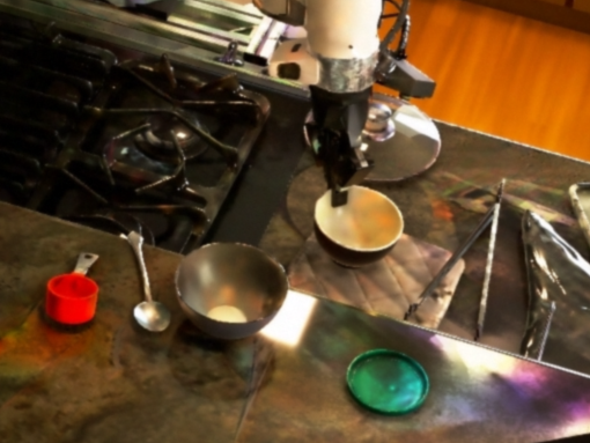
[request] How much distance separates the camera from the spot at (x=301, y=319)? (in feet) Just the number.
[reply] 6.2
[request] I'd like to know which is nearer the camera: the green lid at (x=380, y=375) or the stove grate at (x=91, y=91).
[reply] green lid
[request] distance the stove grate at (x=91, y=91) and the green lid at (x=380, y=375)
(in feet) Just the number.
[reply] 2.3
